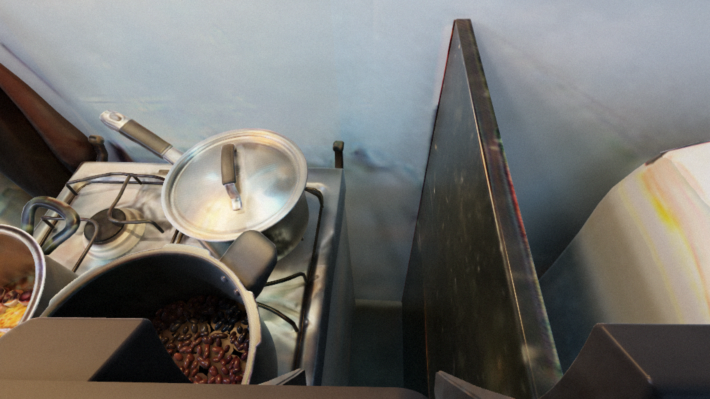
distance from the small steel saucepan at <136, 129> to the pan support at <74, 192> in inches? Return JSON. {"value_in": 9.2}
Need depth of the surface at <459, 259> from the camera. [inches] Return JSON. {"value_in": 16.8}
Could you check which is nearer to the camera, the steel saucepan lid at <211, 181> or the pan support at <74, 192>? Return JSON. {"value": "steel saucepan lid"}
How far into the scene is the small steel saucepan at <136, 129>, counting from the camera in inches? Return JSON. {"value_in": 20.0}
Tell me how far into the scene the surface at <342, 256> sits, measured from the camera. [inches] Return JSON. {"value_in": 28.5}
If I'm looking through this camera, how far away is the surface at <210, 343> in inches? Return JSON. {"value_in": 16.1}
